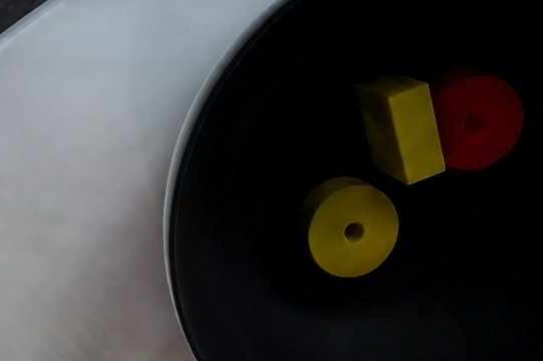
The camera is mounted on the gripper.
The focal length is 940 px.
Input: Could you tell me the width of the yellow disc near 370,246 in cm?
Output: 3.7 centimetres.
Input: The yellow disc near 370,246 is how far from the camera in cm?
Output: 34.2 centimetres.
Input: If you stretched a string from the yellow disc near 370,246 straight to the yellow block near 403,148, how long would it be in cm?
Output: 4.1 centimetres.
